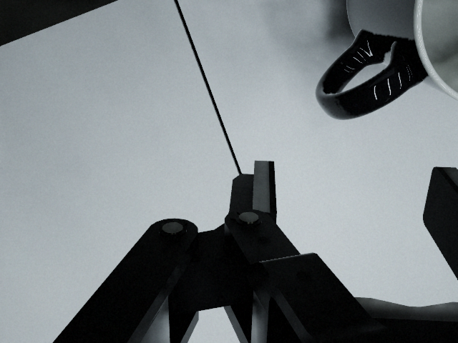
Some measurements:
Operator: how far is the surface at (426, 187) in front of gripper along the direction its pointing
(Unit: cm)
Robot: 13.9cm
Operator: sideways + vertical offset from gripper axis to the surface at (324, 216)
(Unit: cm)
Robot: right: 1.5cm; down: 8.5cm
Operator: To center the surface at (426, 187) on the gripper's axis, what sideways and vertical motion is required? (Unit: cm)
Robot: right: 7.9cm; down: 6.6cm
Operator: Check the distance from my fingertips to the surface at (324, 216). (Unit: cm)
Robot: 15.7cm
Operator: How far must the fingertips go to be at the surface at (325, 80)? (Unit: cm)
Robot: 9.4cm
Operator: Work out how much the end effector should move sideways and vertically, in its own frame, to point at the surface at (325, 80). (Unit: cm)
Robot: right: 0.2cm; up: 1.5cm
